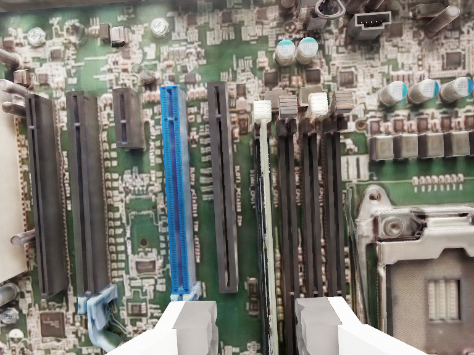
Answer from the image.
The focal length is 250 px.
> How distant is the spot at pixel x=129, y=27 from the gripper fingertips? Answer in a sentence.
The spot at pixel x=129, y=27 lies roughly 13.3 cm from the fingertips.
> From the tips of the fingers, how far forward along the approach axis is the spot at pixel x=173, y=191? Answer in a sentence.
Looking down the gripper's axis, the fingertips are behind the spot at pixel x=173, y=191 by 2.3 cm.
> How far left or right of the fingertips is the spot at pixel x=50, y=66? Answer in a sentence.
The lateral offset of the spot at pixel x=50, y=66 from the gripper fingertips is 9.6 cm left.
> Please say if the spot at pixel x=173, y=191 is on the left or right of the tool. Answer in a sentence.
To center on the spot at pixel x=173, y=191, the arm must translate left.
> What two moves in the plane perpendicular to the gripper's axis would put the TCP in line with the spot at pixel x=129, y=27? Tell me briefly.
It's 5.8 cm left and 11.5 cm up.
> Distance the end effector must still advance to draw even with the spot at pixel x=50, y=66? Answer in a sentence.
For the fingertips to be even with the spot at pixel x=50, y=66, the arm must advance 3.3 cm.
